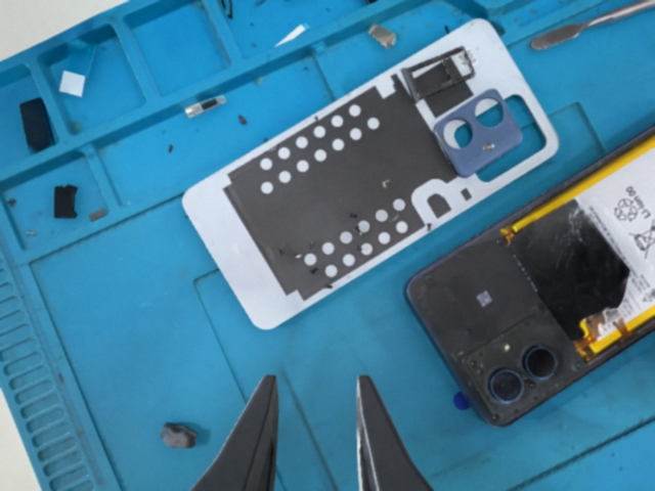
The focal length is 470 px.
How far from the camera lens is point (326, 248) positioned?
0.205 m

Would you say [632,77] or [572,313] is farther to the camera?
[632,77]

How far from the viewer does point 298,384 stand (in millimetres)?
204

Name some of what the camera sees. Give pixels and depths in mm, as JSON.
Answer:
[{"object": "steel double ended spudger", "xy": [541, 40], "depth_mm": 215}, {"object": "small black bracket", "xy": [63, 194], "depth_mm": 206}, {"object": "sim tray", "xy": [410, 84], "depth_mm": 207}, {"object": "black open phone", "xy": [593, 265], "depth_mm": 194}]

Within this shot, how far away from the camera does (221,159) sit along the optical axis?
212mm

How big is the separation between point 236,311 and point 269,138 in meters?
0.080

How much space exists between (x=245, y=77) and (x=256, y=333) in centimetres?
11.5

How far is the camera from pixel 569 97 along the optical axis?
0.708 ft

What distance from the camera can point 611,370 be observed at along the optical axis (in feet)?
0.680

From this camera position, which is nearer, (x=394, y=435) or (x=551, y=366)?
(x=394, y=435)

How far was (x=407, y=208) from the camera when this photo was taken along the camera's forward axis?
207 mm

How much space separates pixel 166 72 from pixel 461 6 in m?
0.140

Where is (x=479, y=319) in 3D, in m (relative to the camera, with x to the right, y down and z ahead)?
(0.064, 0.031, 0.197)

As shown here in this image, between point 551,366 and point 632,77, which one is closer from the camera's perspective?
point 551,366

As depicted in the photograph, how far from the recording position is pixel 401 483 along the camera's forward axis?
0.084 meters

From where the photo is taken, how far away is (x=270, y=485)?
11.3cm

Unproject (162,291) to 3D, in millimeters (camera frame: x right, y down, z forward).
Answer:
(-73, 20, 205)

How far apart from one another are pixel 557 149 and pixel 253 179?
13.7cm
